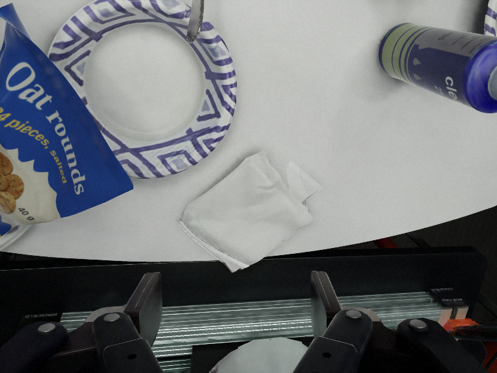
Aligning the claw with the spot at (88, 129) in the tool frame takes 0.098 m left and 0.058 m up.
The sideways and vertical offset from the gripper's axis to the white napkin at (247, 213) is 0.004 m right and 0.041 m down.
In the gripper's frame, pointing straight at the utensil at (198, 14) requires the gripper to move up.
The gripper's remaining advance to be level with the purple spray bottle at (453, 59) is 0.158 m.
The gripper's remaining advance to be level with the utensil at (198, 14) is 0.123 m.
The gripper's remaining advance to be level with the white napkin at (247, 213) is 0.265 m.
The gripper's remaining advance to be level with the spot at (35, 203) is 0.150 m.
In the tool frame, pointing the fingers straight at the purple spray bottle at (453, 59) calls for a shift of 0.153 m right and 0.105 m up.
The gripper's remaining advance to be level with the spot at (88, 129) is 0.112 m.
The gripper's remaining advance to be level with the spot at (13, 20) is 0.125 m.
